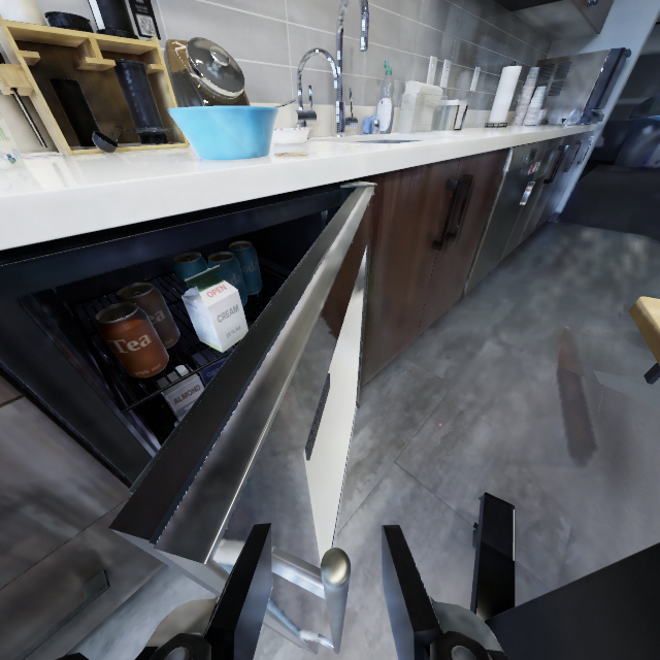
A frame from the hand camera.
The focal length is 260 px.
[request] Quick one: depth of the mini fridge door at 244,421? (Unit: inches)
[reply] 4.5 in
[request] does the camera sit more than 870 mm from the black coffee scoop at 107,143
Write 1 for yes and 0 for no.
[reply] 0
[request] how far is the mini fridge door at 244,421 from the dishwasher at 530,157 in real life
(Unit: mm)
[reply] 1800 mm
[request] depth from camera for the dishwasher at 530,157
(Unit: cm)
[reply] 130.0 cm
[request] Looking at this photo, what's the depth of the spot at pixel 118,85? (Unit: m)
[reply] 0.636 m
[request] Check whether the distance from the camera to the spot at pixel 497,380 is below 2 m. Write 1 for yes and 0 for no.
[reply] 1
